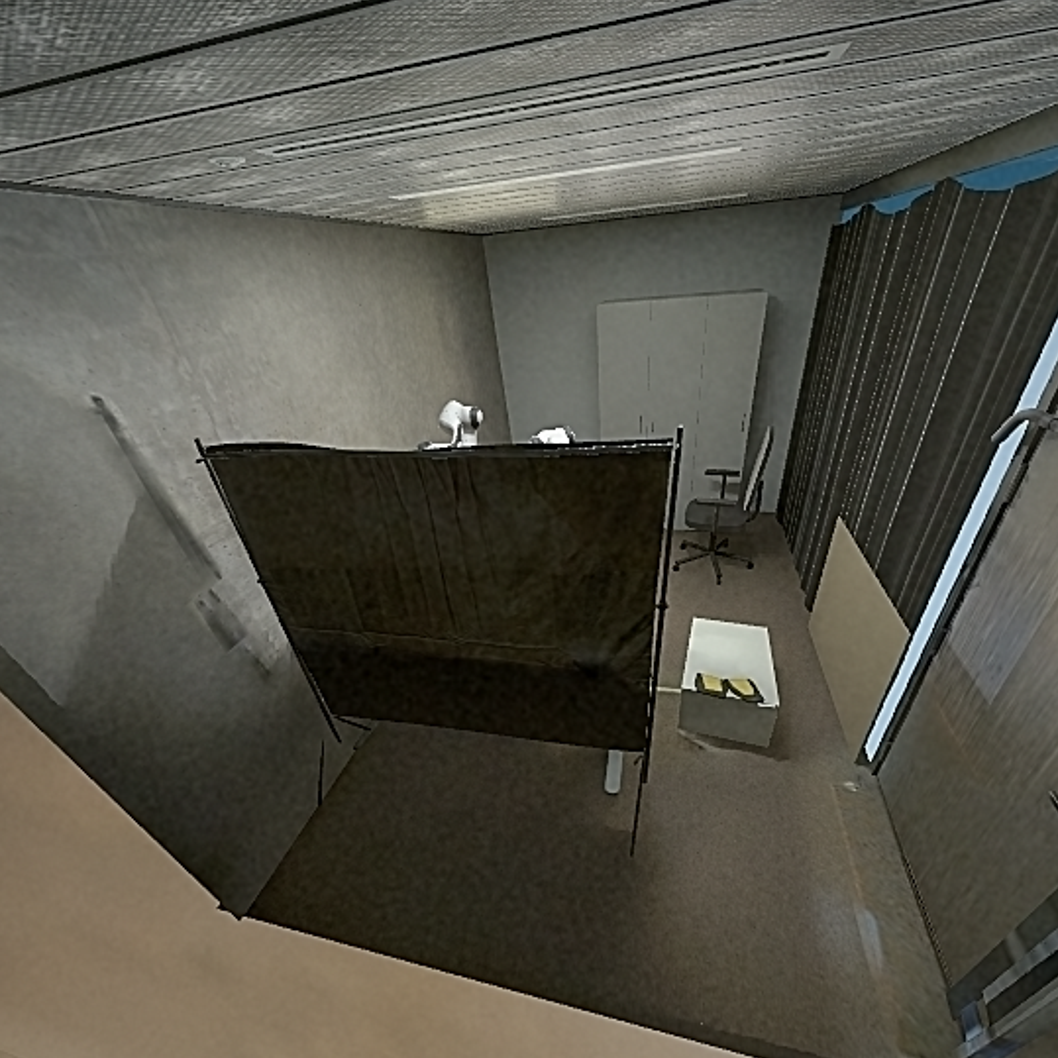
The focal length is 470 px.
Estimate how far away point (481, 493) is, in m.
1.476
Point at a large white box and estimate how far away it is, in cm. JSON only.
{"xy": [737, 699], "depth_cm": 233.8}
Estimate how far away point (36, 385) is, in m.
1.266
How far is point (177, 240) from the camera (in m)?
1.594
